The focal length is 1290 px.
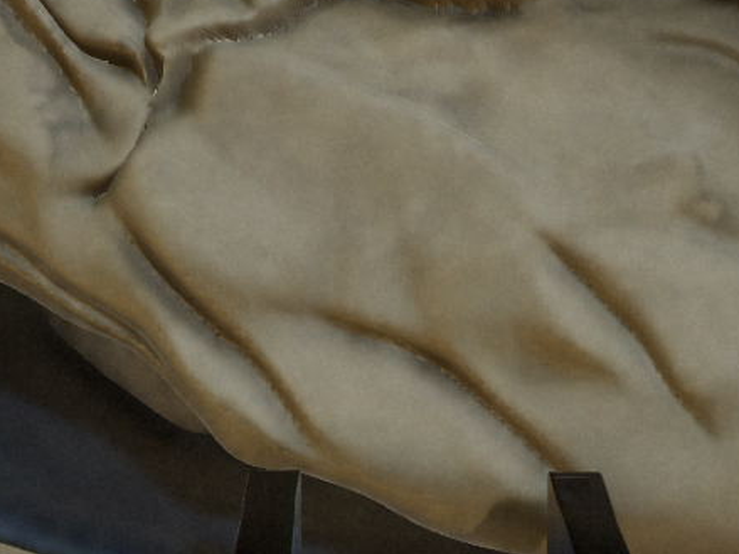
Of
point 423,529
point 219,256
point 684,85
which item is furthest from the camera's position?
point 423,529

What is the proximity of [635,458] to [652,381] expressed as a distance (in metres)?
0.012

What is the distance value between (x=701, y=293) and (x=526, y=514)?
0.044m

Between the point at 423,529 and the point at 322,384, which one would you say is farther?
the point at 423,529

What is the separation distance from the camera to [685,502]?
0.201 meters

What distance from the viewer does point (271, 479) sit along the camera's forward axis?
0.177 metres

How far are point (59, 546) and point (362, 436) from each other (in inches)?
2.32

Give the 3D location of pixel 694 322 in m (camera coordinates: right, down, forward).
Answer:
(0.050, 0.007, 0.201)

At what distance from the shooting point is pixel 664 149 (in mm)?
202

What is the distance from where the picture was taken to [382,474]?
0.655ft

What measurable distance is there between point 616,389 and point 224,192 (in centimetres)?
6.7

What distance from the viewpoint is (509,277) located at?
0.196 m

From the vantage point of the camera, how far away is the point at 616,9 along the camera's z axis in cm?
21.3

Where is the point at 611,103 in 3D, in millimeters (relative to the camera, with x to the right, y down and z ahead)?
(39, -28, 208)

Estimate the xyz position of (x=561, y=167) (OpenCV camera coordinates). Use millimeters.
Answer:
(30, -17, 201)

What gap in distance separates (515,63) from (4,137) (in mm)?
81

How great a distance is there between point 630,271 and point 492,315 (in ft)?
0.074

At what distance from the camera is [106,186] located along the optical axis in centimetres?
19.6

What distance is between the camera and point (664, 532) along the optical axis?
0.669 feet

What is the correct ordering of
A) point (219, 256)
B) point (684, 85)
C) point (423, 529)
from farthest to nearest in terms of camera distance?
point (423, 529)
point (684, 85)
point (219, 256)

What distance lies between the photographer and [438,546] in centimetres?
27.1

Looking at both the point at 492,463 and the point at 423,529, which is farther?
the point at 423,529

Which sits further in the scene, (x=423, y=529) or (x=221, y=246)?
(x=423, y=529)
